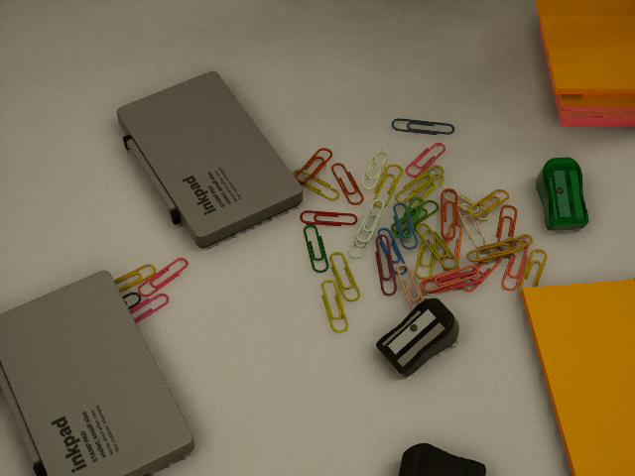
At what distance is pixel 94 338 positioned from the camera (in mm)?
439

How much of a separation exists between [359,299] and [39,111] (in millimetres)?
205

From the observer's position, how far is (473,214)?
0.489 meters

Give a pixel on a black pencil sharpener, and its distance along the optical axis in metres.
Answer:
(438, 328), 0.439 metres

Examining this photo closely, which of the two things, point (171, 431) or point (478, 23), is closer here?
point (171, 431)

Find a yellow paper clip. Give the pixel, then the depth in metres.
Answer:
(331,325), 0.458 metres

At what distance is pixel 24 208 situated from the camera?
1.632ft

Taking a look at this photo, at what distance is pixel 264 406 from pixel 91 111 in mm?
198

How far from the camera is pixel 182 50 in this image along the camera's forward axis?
564mm

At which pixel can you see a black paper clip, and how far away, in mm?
[438, 123], 532 mm

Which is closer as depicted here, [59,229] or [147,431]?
[147,431]

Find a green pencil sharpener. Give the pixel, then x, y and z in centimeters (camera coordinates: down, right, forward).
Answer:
[562, 177], at (-3.0, 12.0, 49.2)

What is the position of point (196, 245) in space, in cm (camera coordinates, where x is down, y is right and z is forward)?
(0.4, -5.8, 48.1)

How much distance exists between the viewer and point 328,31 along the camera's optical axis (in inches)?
22.63

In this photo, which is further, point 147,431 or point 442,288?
point 442,288

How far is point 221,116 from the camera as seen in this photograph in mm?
519

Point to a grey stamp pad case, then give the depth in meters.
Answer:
(205, 143), 0.508 meters

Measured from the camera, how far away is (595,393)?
435mm

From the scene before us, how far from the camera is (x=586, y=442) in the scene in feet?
1.381

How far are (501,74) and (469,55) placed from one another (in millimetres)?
22

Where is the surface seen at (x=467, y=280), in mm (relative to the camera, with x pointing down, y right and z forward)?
(20, 71, 476)
